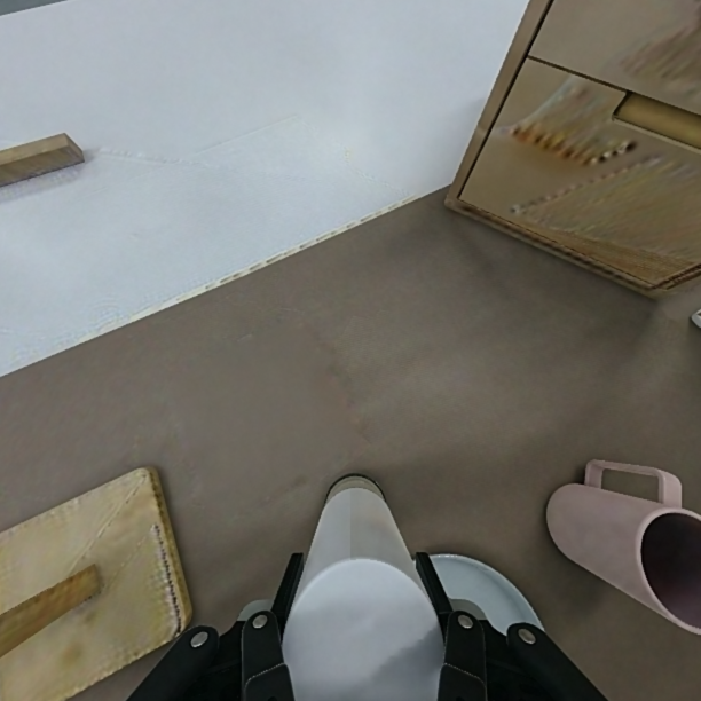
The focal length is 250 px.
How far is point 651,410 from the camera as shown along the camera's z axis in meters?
0.303

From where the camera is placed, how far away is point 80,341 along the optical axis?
332 mm

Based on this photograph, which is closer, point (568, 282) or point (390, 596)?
point (390, 596)

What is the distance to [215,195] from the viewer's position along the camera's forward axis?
40.6 cm

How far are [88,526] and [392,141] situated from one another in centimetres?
66.9

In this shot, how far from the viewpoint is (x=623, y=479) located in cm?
28.0

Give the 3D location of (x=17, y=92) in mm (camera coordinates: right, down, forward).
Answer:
(-600, -465, 476)

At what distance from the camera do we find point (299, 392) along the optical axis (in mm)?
311

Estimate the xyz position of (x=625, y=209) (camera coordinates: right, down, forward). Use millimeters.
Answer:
(317, -161, 284)

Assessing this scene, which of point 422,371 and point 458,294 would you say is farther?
point 458,294

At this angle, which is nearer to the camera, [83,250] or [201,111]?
[83,250]

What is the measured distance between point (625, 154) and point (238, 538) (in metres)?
0.562

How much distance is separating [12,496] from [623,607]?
0.662 metres

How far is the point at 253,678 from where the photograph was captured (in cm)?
6.7

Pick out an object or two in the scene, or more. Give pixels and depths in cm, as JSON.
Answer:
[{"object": "wooden cup rack", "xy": [118, 595], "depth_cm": 23.9}, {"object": "pink cup", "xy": [655, 542], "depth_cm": 22.6}, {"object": "wooden bar", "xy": [36, 157], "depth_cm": 39.7}]

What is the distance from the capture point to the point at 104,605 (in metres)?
0.237

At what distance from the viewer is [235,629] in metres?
0.091

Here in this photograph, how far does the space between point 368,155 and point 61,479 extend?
613 millimetres
